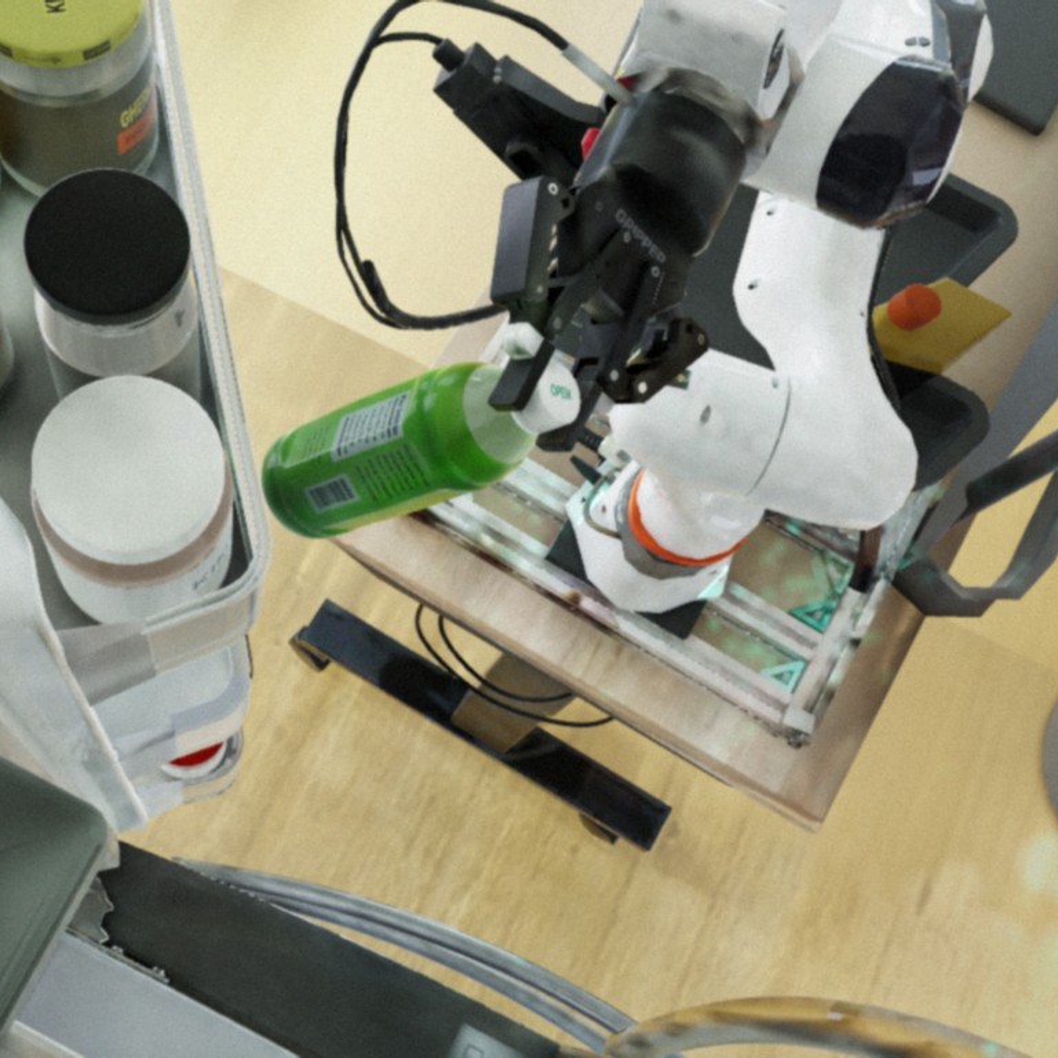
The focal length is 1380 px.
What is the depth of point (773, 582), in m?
1.518
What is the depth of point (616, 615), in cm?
144.9
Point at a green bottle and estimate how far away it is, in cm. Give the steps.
Location: (415, 434)
Edges: (372, 392), (418, 510)
Size in the image = sqrt((418 - 372)^2 + (510 - 392)^2) = 127 px
True size ≈ 6.7 cm
Depth = focal length * true size / size in the image = 1380 * 6.7 / 127 = 72.8 cm
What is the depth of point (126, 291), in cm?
52.3
